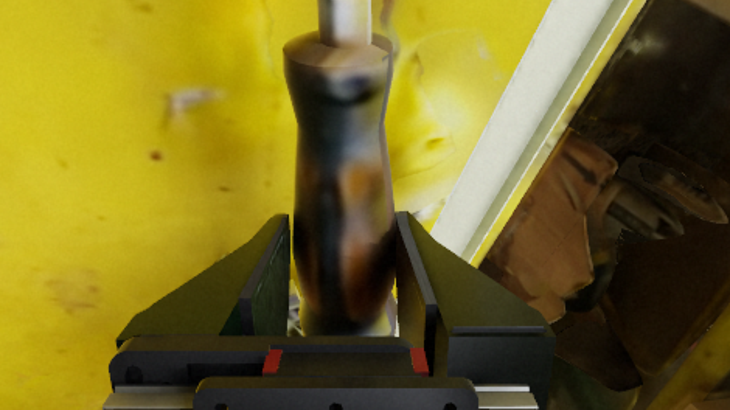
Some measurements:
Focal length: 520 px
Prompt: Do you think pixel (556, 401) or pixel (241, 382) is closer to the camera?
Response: pixel (241, 382)

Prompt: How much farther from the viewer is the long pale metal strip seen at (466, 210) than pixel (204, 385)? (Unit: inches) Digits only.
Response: 7.8

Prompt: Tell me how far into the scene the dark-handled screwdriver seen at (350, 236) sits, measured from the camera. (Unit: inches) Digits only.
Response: 6.3

